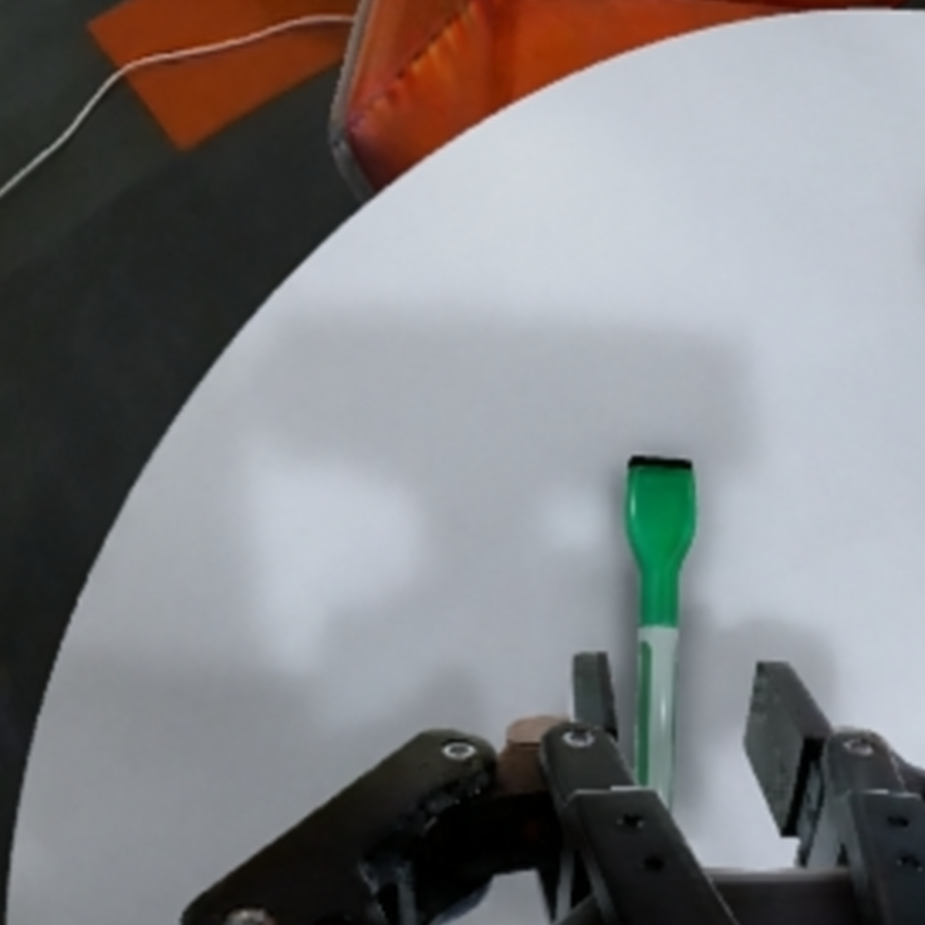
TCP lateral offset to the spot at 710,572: right 17 mm
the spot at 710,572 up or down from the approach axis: up
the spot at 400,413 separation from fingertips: 121 mm
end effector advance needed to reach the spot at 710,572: 58 mm
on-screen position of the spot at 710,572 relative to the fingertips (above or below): above
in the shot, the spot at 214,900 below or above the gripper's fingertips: below
